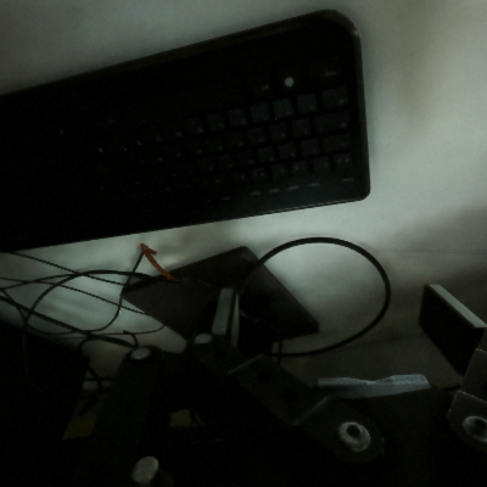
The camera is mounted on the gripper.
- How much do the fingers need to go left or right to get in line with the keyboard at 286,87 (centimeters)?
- Left: 1.2 cm
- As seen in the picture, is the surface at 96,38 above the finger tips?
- Yes
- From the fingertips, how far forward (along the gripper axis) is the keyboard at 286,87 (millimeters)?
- Approximately 130 mm
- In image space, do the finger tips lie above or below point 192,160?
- Below
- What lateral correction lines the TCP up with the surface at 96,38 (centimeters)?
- Left: 15.6 cm
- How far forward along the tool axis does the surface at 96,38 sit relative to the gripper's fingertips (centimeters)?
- Approximately 14.8 cm
